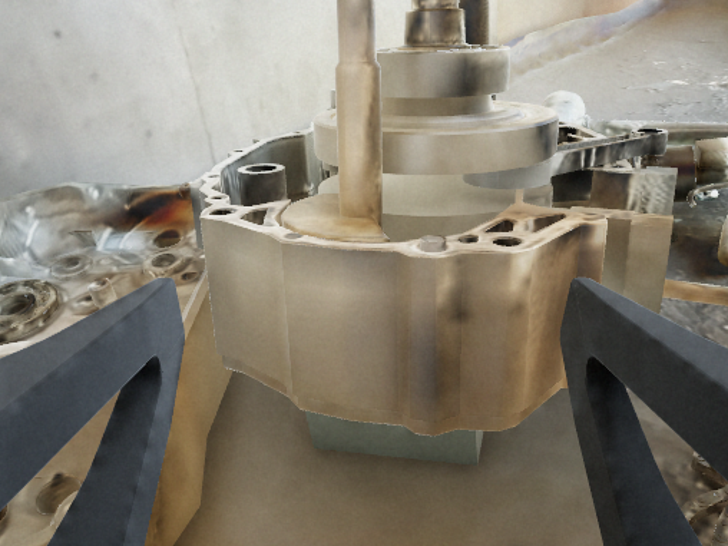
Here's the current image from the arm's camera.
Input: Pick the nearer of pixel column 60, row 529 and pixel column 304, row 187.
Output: pixel column 60, row 529
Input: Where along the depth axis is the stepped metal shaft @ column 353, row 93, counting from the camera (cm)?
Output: 22.6
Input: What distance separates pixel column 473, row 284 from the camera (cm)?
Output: 20.7
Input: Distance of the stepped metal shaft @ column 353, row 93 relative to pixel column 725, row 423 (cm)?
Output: 17.8
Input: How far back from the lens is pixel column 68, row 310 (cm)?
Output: 38.1
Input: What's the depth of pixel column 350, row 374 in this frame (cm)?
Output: 22.7
